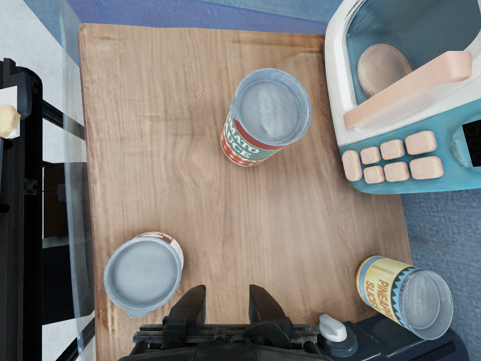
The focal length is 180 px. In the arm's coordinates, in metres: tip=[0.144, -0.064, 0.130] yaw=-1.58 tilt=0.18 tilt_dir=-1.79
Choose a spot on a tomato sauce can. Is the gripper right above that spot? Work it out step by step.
Tomato sauce can: at (245, 149)
Where the gripper would land: (218, 271)
Error right in the picture: about 0.019 m
Error up in the picture: about 0.127 m
Picture right, in the arm's axes = (cos(yaw), sin(yaw)) = (cos(-1.58), sin(-1.58)) = (-0.009, -1.000)
Picture up, in the arm's axes = (-sin(yaw), cos(yaw)) = (1.000, -0.009)
Move = error right * picture right + error up * picture up = 0.019 * (-0.009, -1.000) + 0.127 * (1.000, -0.009) = (0.127, -0.020) m
Target = tip + move = (0.144, -0.064) + (0.127, -0.020) = (0.271, -0.084) m
Distance to move = sqrt(0.127^2 + (-0.020)^2) = 0.129 m
Lined up (within 0.02 m)? 0.129 >= 0.02, so no
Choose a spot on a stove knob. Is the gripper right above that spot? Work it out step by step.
Stove knob: at (328, 324)
Where the gripper would land: (218, 271)
Error right in the picture: about 0.124 m
Error up in the picture: about -0.059 m
Picture right, in the arm's axes = (cos(yaw), sin(yaw)) = (cos(-1.58), sin(-1.58)) = (-0.009, -1.000)
Picture up, in the arm's axes = (-sin(yaw), cos(yaw)) = (1.000, -0.009)
Move = error right * picture right + error up * picture up = 0.124 * (-0.009, -1.000) + (-0.059) * (1.000, -0.009) = (-0.060, -0.123) m
Target = tip + move = (0.144, -0.064) + (-0.060, -0.123) = (0.084, -0.187) m
Distance to move = sqrt((-0.060)^2 + (-0.123)^2) = 0.137 m
Lined up (within 0.02 m)? 0.137 >= 0.02, so no
